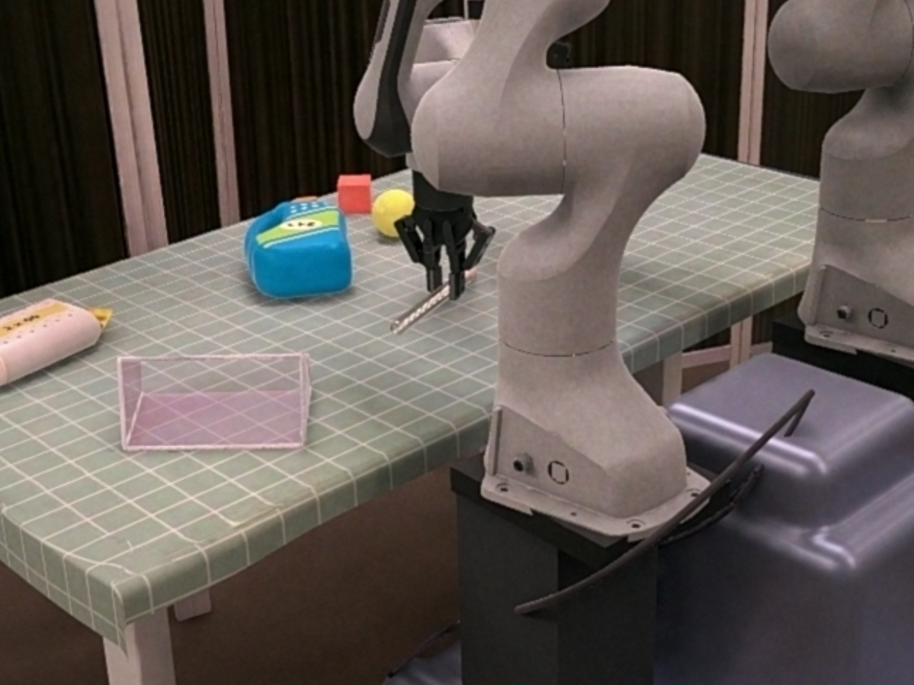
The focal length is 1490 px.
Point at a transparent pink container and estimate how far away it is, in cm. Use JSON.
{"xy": [235, 416], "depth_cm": 161.3}
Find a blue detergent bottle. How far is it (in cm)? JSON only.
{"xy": [317, 249], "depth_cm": 189.4}
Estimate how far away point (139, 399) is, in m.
1.656
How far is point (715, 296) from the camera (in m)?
1.866
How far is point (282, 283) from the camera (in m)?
1.896
